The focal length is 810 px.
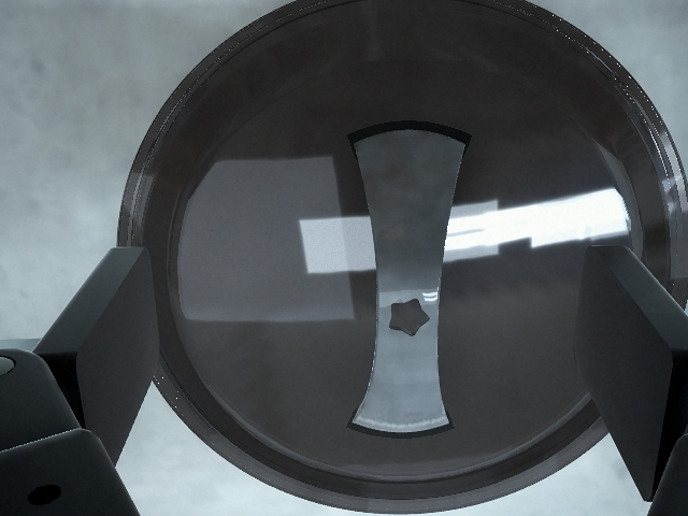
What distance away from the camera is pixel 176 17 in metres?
0.146

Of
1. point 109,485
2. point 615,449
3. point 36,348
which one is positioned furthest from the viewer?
point 615,449

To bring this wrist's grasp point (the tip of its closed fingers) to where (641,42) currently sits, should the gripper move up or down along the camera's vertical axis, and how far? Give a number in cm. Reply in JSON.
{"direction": "up", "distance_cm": 4.4}

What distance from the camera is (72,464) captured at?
0.065 metres

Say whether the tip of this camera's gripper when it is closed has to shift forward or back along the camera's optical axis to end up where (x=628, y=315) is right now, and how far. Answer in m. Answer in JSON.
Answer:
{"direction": "back", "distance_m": 0.030}

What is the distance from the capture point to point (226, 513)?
0.186 m

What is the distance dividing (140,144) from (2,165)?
0.027m

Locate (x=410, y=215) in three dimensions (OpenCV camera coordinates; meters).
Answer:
(0.011, -0.007, 0.140)

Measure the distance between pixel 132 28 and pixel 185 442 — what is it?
0.292 feet

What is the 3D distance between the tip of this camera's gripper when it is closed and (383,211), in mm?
13

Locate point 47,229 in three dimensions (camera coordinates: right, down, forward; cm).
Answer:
(-5.9, -0.6, 16.1)

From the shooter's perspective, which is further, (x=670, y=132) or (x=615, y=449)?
(x=615, y=449)

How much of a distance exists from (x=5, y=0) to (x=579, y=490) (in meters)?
0.156

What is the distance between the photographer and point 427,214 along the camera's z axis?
0.140 m

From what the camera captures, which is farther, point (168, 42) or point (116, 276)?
point (168, 42)

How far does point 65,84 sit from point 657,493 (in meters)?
0.127

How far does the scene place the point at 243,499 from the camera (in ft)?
0.606

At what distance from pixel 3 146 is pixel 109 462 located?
0.351ft

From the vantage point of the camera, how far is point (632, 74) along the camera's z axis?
148 millimetres

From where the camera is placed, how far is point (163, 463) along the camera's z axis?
0.595 ft

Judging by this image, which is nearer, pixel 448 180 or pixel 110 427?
pixel 110 427

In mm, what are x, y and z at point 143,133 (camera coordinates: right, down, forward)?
(-38, -24, 154)

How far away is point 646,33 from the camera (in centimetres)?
14.5

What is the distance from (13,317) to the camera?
0.553 ft

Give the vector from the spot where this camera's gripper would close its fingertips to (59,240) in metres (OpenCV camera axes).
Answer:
(-0.061, -0.008, 0.022)

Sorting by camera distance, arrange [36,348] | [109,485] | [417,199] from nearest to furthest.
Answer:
[109,485], [36,348], [417,199]
